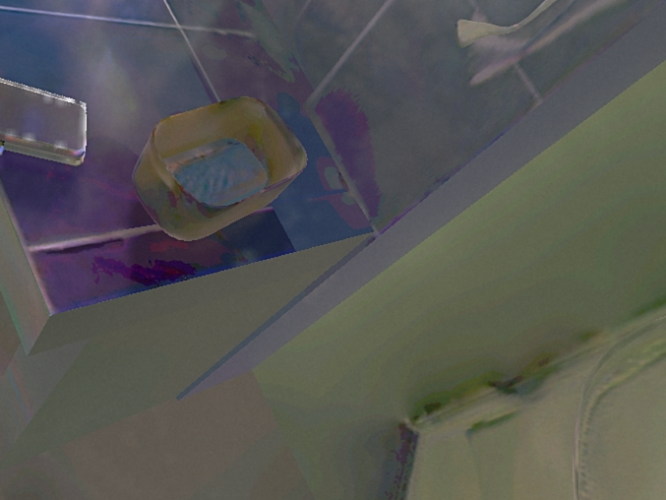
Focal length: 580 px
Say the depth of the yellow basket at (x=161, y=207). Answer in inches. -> Roughly 23.0 inches.
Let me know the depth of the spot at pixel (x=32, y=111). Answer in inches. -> Roughly 22.8 inches.
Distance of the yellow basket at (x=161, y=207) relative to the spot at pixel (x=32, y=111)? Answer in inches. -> Roughly 6.2 inches.
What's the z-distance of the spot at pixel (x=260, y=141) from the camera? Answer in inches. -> Roughly 28.6 inches.
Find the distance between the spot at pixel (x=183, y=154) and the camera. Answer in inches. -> Roughly 25.4 inches.
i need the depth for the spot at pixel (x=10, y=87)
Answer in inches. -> Roughly 22.9 inches.
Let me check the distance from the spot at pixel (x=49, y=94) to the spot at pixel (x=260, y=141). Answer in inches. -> Roughly 9.3 inches.
